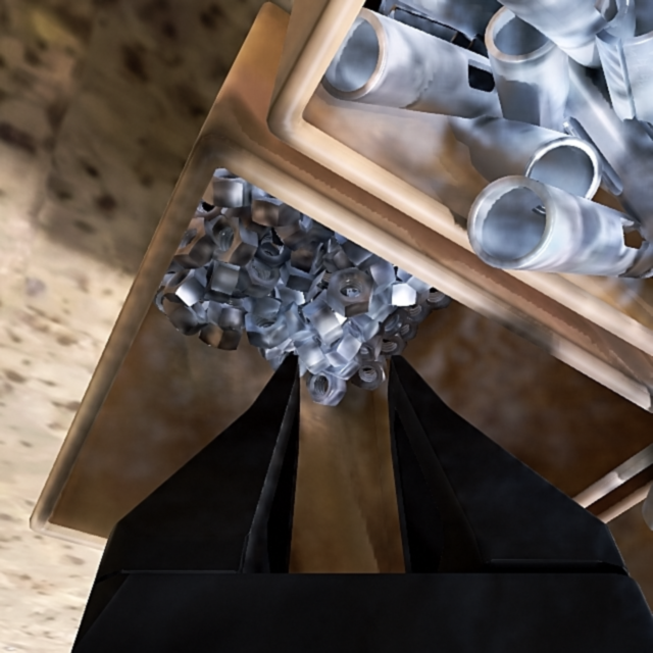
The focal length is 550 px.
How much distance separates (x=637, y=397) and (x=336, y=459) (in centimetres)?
11.8

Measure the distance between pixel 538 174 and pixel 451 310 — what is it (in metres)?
0.108

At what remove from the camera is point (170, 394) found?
182 millimetres

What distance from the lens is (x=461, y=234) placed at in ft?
0.273

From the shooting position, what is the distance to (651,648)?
6.2 cm

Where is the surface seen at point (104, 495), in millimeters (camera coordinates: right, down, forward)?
(-59, 45, 147)

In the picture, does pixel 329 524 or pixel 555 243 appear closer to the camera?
pixel 555 243

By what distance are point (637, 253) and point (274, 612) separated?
0.087 m

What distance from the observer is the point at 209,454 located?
3.69 inches

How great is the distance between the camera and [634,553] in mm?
234

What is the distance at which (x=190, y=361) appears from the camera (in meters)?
0.197

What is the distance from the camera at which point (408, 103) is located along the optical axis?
9.3cm

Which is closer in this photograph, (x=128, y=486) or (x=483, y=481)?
(x=483, y=481)

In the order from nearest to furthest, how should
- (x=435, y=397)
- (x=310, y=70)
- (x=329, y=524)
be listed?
(x=310, y=70) < (x=435, y=397) < (x=329, y=524)

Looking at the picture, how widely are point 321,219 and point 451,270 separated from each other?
0.076 ft

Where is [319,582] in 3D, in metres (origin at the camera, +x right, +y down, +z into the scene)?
(-0.001, 0.032, 0.068)

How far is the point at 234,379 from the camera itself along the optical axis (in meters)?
0.203

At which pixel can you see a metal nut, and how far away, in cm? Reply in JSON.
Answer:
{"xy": [245, 242], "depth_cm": 16.8}
